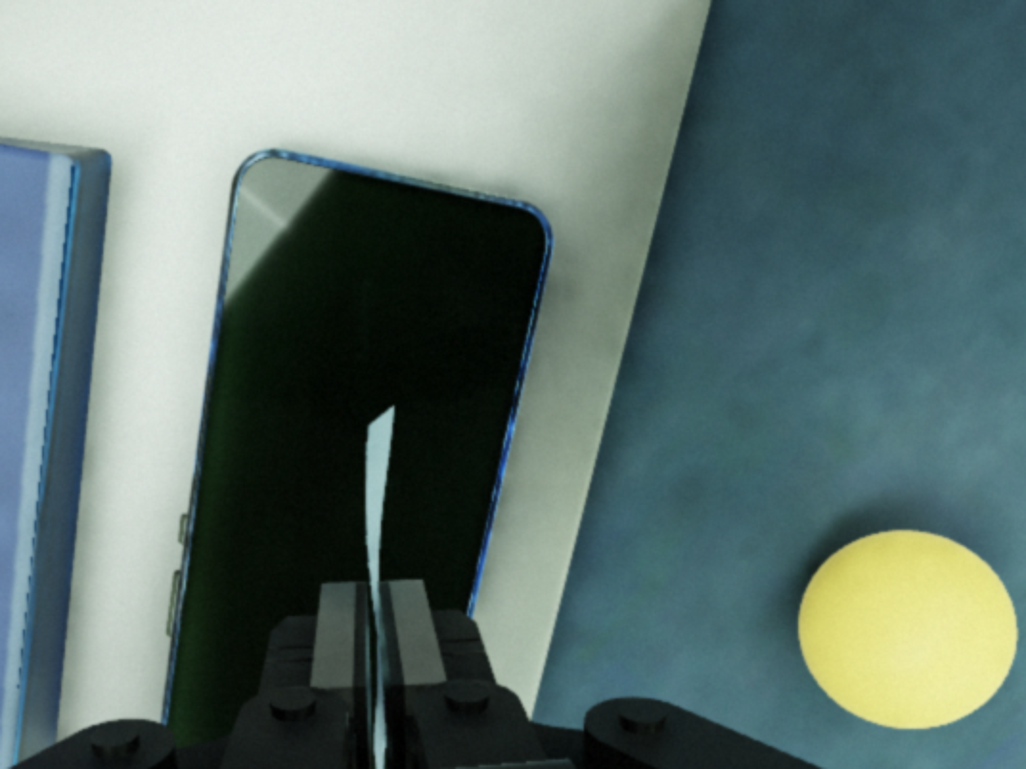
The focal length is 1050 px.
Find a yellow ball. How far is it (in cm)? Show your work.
Location: (917, 609)
Edge pixels: (907, 530), (907, 728)
Size in pixels = 728 - 530 = 198 px
Physical size ≈ 4.9 cm
Distance from the camera = focal length · physical size / size in pixels = 1050 · 4.9 / 198 = 26.0 cm
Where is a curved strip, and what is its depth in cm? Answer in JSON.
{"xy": [381, 442], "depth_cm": 14.6}
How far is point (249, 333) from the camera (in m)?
0.24
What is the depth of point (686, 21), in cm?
23.8
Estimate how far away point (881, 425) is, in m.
0.28
